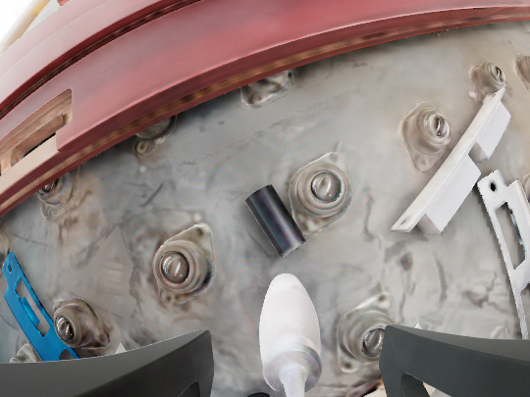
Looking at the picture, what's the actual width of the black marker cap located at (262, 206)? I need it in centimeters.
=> 1.5
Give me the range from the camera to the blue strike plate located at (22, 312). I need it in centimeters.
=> 11.8
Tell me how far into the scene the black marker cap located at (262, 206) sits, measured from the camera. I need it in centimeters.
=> 12.3
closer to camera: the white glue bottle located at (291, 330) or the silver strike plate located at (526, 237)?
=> white glue bottle
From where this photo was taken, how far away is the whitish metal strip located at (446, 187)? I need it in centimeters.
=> 12.2
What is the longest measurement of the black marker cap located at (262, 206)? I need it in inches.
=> 1.2
